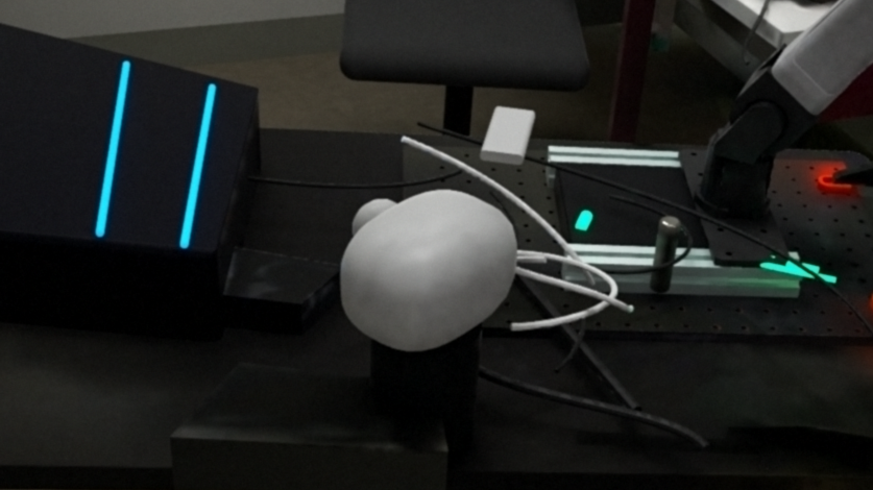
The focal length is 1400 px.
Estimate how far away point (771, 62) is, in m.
1.239
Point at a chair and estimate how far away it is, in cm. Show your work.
Pixel: (408, 16)
Edge pixels: (341, 45), (588, 60)
Size in the image = sqrt((588 - 341)^2 + (60 - 45)^2) = 247 px
True size: about 42.0 cm
Depth = focal length * true size / size in the image = 1400 * 42.0 / 247 = 238.1 cm
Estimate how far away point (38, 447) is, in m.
1.022
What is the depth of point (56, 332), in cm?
113.4
